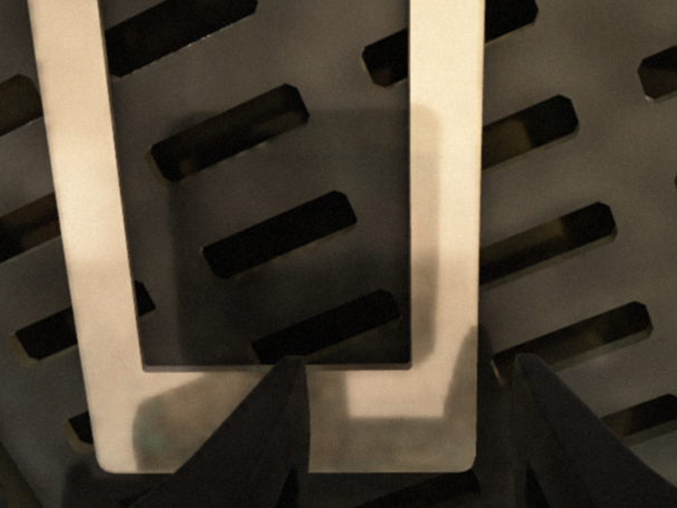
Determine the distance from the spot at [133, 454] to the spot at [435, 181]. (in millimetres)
about 79 mm
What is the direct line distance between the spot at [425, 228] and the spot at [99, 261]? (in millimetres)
about 58 mm
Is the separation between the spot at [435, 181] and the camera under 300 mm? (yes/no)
yes
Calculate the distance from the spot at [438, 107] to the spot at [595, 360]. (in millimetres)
about 56 mm
